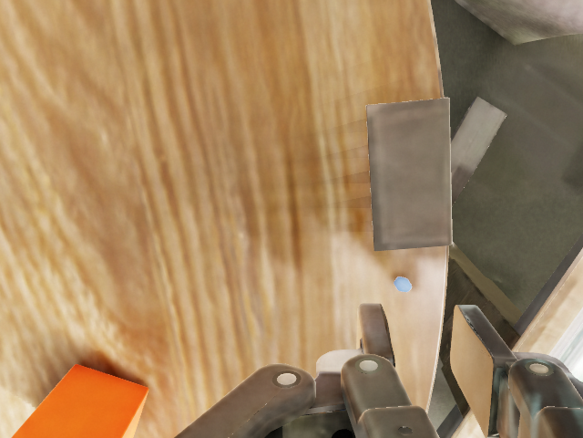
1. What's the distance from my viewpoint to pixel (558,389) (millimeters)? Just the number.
112
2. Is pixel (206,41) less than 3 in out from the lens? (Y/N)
N
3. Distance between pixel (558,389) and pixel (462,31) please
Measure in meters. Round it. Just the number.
1.14
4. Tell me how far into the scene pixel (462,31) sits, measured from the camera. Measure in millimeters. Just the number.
1131
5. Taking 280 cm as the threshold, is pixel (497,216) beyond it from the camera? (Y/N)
N
